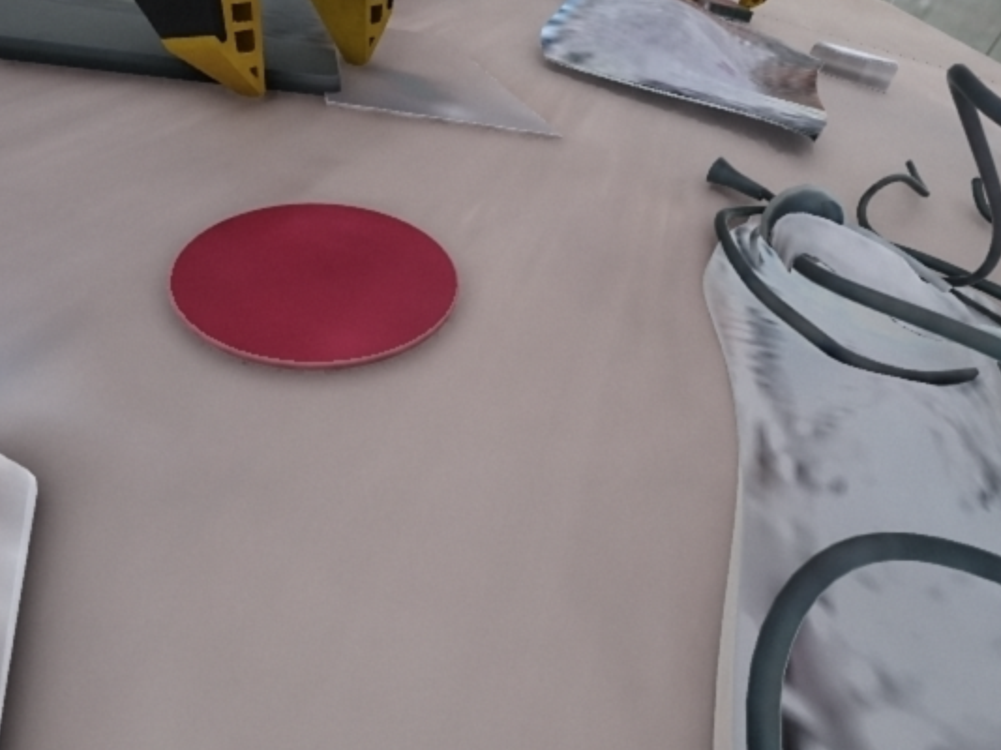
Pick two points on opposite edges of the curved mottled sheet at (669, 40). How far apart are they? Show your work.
Actual size ~ 23.3 cm
Opposite edges: (560, 8), (816, 85)
Size in the image = sqrt((816 - 560)**2 + (85 - 8)**2) = 267 px
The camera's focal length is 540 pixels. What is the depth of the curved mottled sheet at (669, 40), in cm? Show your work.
Distance = focal length * actual size / size in the image = 540 * 23.3 / 267 = 47.1 cm
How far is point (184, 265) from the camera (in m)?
0.165
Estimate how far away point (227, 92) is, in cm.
27.0
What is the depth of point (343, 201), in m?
0.217
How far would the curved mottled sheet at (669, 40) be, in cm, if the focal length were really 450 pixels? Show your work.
Distance = focal length * actual size / size in the image = 450 * 23.3 / 267 = 39.3 cm
